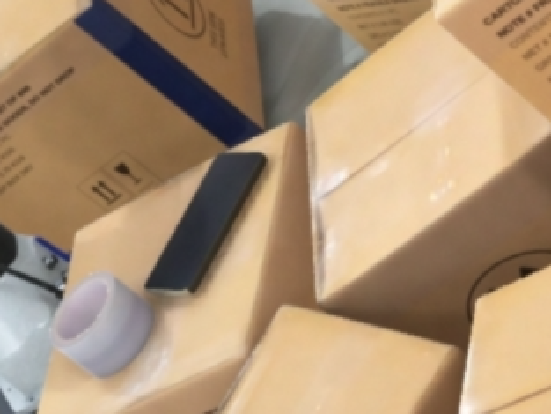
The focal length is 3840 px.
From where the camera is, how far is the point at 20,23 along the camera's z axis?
4.780 metres

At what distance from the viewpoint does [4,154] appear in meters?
4.806

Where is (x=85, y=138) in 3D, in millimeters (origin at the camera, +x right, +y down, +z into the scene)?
(-238, -86, 4797)

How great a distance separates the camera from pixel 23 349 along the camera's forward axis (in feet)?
14.700

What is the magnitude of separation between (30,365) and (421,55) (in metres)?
0.685

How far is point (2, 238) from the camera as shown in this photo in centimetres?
451.7

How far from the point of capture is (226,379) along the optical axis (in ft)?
13.231

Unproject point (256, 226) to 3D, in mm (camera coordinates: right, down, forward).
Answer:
(-21, 21, 4132)

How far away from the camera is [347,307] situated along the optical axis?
12.986ft

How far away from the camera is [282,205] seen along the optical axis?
4.137 m

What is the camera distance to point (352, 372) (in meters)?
3.834

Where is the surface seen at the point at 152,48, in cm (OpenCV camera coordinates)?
(-15.2, -19.5, 473.1)

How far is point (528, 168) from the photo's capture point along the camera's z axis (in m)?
3.850
